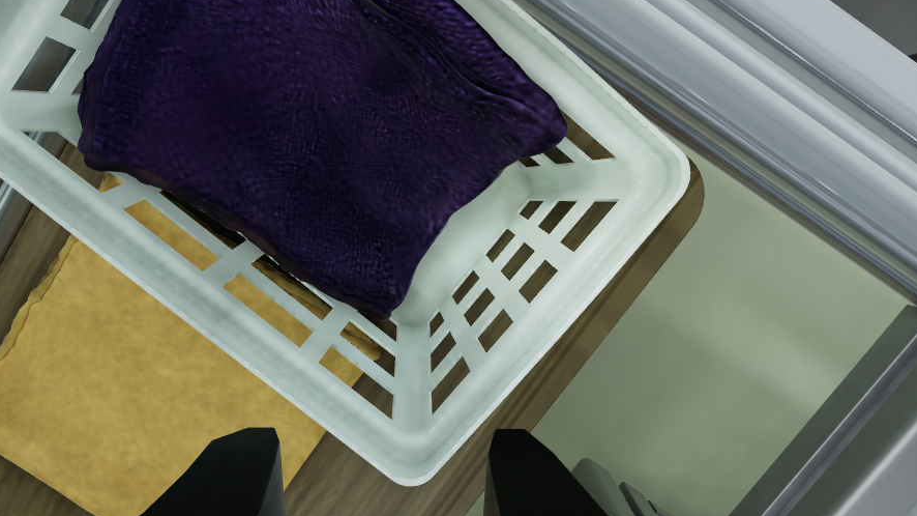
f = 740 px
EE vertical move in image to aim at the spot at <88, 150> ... Up
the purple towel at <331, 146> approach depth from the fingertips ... 4 in
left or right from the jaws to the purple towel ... Left
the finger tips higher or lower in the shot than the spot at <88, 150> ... Lower
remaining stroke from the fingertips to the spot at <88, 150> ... 3 in
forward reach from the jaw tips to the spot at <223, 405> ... 3 in
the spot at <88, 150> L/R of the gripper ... Left
